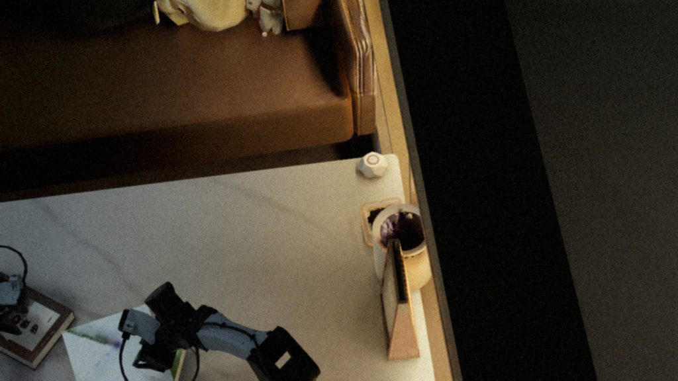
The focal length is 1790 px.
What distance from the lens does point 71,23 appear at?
4725mm

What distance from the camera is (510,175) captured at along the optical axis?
355.0 cm

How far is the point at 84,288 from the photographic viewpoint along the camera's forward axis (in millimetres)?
3950

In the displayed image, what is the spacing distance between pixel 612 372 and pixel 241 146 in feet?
3.703

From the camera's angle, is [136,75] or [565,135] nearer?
[136,75]

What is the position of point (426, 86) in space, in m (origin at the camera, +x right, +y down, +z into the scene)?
(0.181, -0.215, 3.687)

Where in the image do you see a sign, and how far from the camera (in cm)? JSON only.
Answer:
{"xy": [400, 321], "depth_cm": 367.9}

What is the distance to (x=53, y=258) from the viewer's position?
3.999 metres

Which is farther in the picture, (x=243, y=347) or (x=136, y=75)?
(x=136, y=75)

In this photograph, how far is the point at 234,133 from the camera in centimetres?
463.8

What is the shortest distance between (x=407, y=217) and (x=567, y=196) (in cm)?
116.7

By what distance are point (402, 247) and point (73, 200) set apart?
771 mm

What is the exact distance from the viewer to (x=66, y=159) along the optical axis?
462.2 cm

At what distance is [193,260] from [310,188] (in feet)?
1.048

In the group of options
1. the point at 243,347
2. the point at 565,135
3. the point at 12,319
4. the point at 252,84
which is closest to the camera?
the point at 243,347

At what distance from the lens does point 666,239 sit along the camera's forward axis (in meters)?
4.827

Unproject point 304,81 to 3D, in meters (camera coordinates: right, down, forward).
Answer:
(-0.088, -0.284, 4.630)

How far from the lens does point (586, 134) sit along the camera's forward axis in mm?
5036
